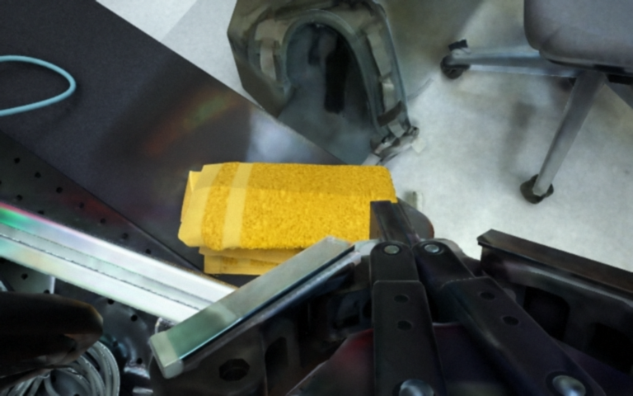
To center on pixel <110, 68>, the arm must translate left.
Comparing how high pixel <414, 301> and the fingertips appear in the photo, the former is lower.
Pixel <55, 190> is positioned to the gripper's left.
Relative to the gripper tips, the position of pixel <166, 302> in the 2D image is lower.
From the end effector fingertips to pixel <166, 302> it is 24 cm.
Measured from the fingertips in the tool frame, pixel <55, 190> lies 26 cm left, 8 cm down and 23 cm forward.
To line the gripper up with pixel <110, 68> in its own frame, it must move 2 cm up.
